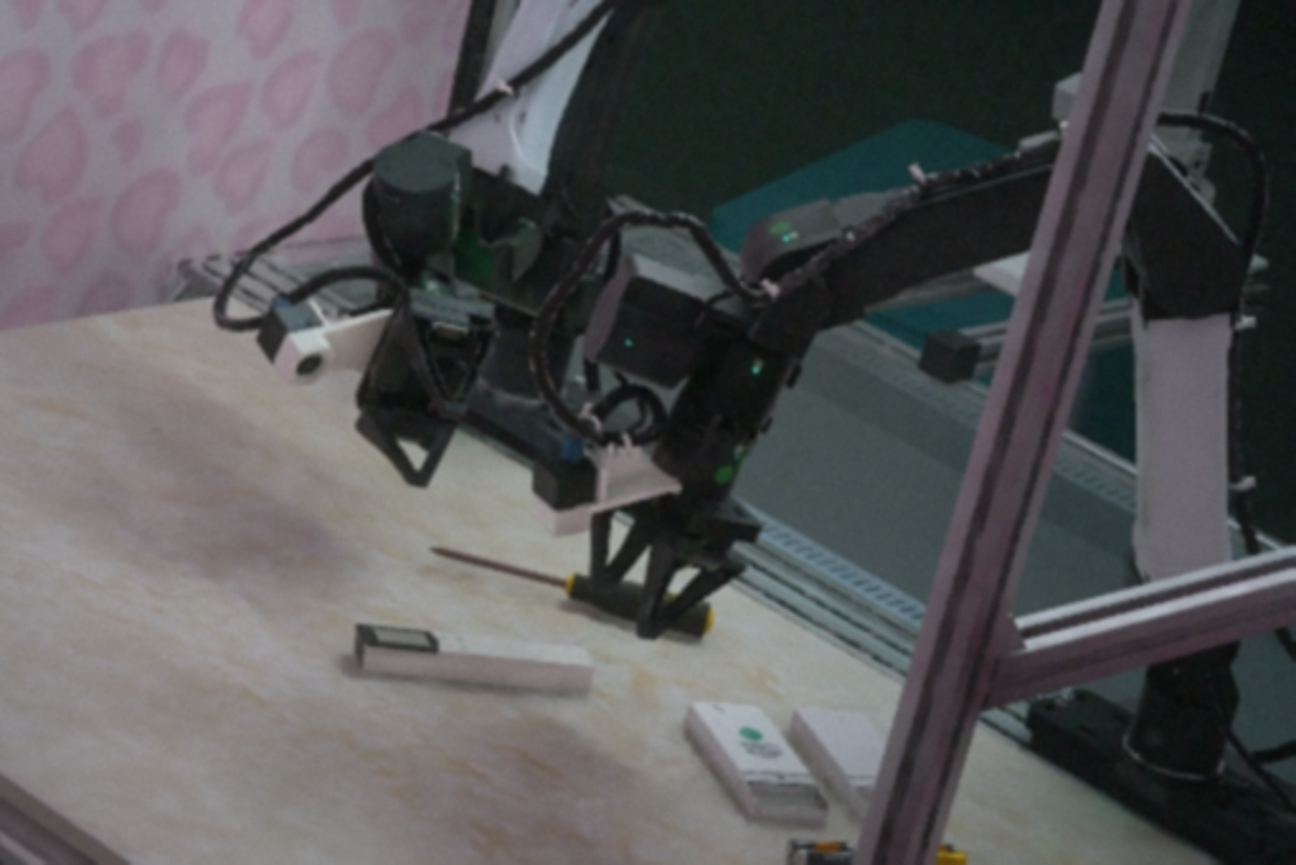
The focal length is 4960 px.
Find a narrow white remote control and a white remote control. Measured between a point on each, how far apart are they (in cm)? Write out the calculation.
Narrow white remote control: pixel (419, 648), depth ≈ 322.5 cm
White remote control: pixel (741, 741), depth ≈ 321.5 cm
Gap in the image plane ≈ 21.7 cm
Depth gap = 322.5 - 321.5 = 1.0 cm
Straight-line distance = sqrt(gap in the image plane^2 + depth gap^2) = sqrt(21.7^2 + 1.0^2) = 21.7 cm
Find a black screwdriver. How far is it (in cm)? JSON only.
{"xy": [627, 602], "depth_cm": 338.3}
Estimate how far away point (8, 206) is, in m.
3.683
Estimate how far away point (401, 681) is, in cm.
322.3
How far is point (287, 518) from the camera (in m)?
3.425
